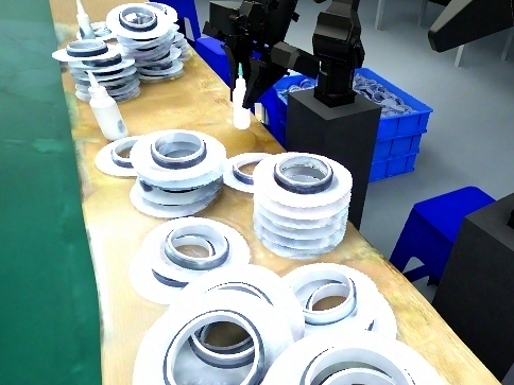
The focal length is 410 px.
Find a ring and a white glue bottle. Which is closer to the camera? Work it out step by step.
Ring: pixel (159, 259), depth: about 41.7 cm
White glue bottle: pixel (242, 119), depth: about 59.4 cm
Compare the depths: 41.7 < 59.4
Answer: ring
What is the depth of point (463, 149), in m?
2.068
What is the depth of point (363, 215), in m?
1.568
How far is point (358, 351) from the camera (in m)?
0.251
